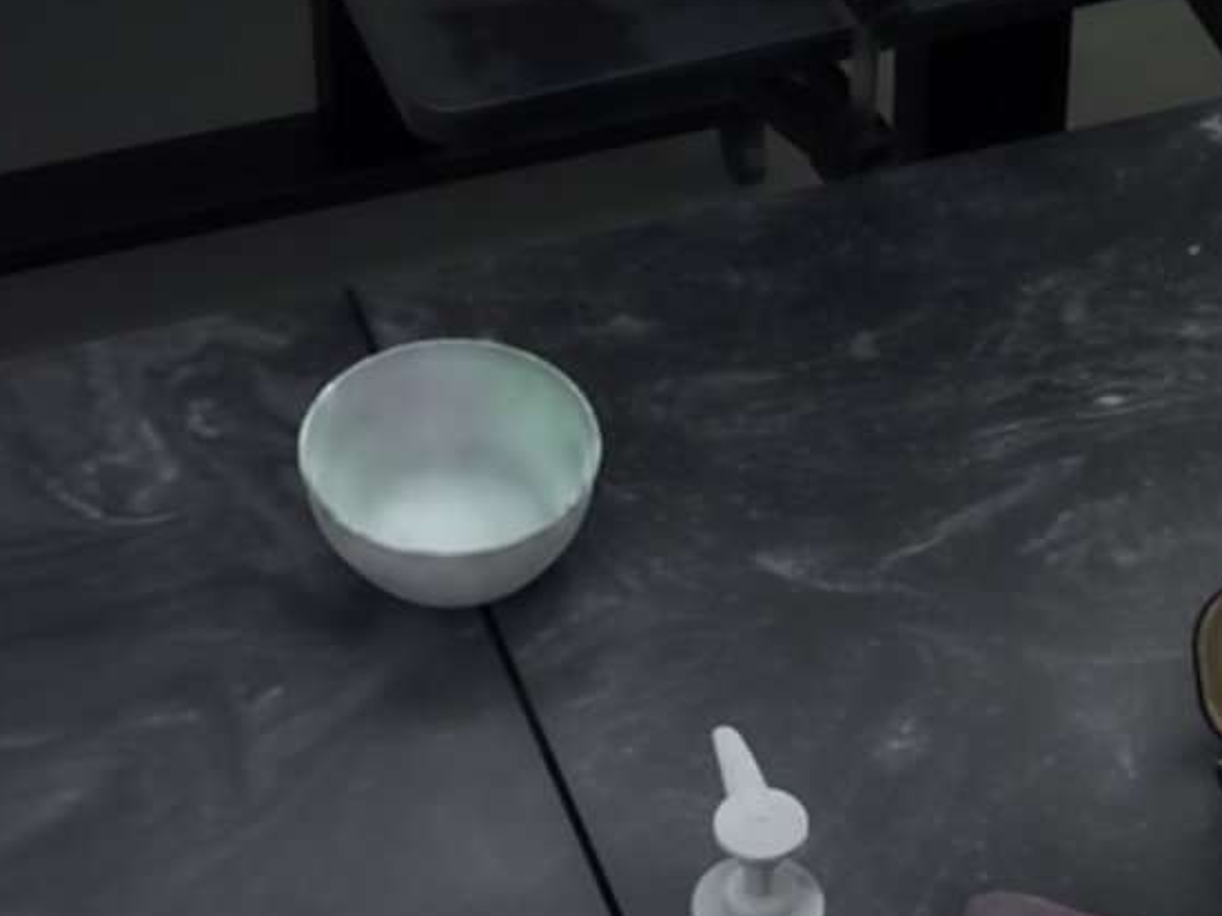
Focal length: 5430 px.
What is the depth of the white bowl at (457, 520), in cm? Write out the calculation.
Real size ≈ 11.6 cm
Opposite edges: (303, 421), (583, 514)
Apparent size = √((583 − 303)² + (514 − 421)²) = 295 px
Depth = focal length × real size ÷ apparent size = 5430 × 11.6 ÷ 295 = 213.5 cm
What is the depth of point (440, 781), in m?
2.012
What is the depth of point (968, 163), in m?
2.303
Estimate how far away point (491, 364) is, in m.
2.126
